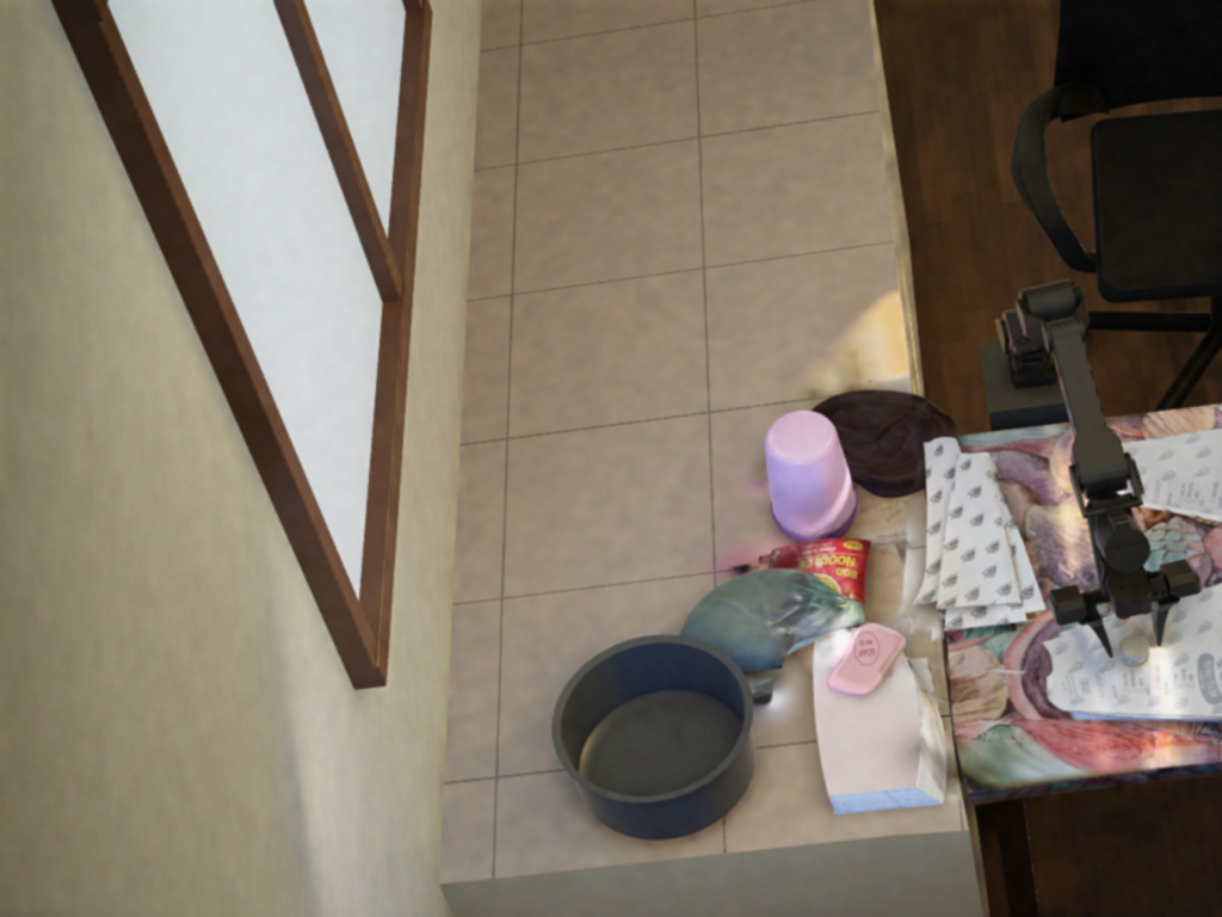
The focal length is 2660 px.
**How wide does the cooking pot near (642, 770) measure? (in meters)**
0.26 m

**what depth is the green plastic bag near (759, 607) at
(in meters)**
3.52 m

